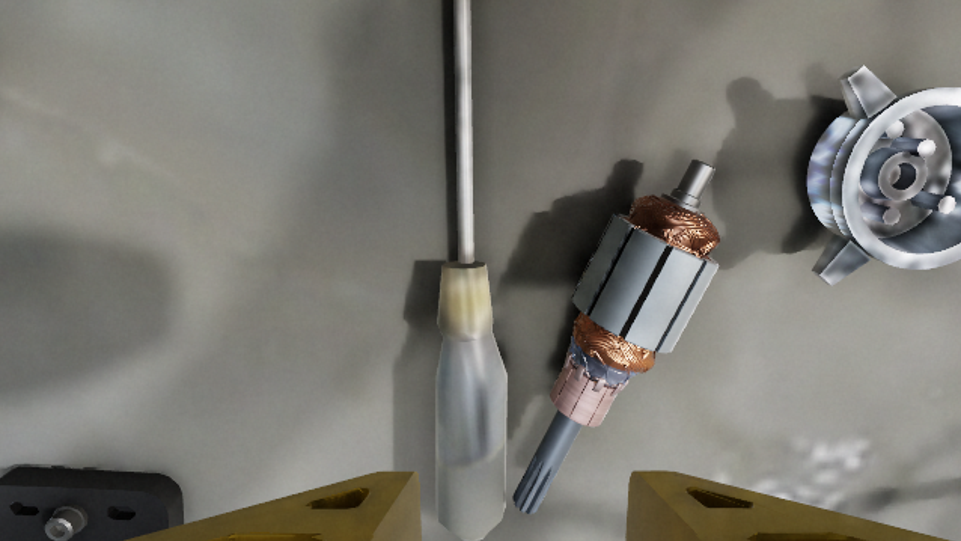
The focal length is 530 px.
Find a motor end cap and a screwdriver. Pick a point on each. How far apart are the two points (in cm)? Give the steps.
Motor end cap: at (931, 165), depth ≈ 18.4 cm
Screwdriver: at (466, 436), depth ≈ 18.2 cm
Gap in the image plane ≈ 18.6 cm
Depth gap = 18.4 − 18.2 = 0.2 cm
Distance = √(gap in the image plane² + depth gap²) = √(18.6² + 0.2²) = 18.6 cm
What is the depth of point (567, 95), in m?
0.185
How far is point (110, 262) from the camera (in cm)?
19.2
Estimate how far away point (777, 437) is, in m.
0.216
